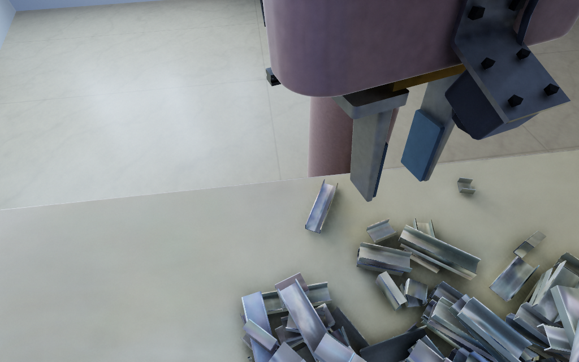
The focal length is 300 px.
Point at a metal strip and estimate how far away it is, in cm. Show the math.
Position in the image: (307, 327)
Opposite edges: (296, 325), (317, 314)
Span in pixels = sqrt((317 - 296)^2 + (325 - 314)^2) = 24 px
Physical span ≈ 1.3 cm
Distance = focal length * physical span / span in pixels = 300 * 1.3 / 24 = 16.2 cm
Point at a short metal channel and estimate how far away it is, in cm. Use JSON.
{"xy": [381, 227], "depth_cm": 23.6}
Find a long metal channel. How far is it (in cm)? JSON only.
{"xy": [463, 263], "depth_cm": 20.1}
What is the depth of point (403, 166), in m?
1.29
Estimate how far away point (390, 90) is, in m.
0.12
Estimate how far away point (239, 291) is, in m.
0.21
